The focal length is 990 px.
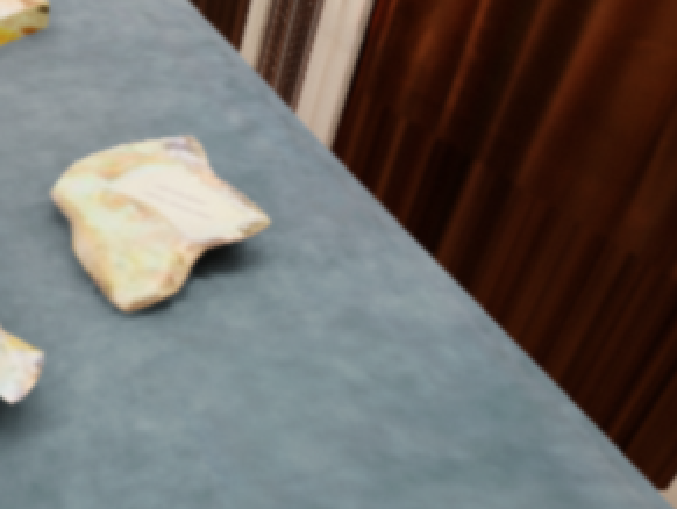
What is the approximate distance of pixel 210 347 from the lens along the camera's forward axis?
0.592 meters

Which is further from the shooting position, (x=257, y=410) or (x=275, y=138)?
(x=275, y=138)

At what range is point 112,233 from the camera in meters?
0.613

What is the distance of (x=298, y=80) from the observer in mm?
1262

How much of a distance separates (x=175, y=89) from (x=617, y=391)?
0.801 meters

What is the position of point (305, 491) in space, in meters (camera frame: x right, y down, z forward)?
(-0.018, 0.123, 0.533)

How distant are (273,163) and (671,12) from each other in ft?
1.655

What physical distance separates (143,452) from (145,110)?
0.327m

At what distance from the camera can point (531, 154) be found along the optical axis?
45.39 inches

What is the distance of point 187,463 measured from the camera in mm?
526

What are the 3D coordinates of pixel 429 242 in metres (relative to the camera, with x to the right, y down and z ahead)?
(0.107, -0.016, 1.244)

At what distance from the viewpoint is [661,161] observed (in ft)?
3.743

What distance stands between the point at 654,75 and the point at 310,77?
1.194 feet

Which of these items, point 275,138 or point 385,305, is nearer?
point 385,305

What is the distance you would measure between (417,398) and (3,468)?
24.2cm

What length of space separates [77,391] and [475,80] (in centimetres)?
68.5

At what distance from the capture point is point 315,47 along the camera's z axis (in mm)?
1135

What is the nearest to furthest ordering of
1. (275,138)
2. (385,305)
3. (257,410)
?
(257,410), (385,305), (275,138)

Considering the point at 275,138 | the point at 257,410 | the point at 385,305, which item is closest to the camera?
the point at 257,410

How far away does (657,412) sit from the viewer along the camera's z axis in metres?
1.376

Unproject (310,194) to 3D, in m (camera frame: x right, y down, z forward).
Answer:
(-0.021, -0.044, 0.731)

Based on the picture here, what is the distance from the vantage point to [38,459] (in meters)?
0.503
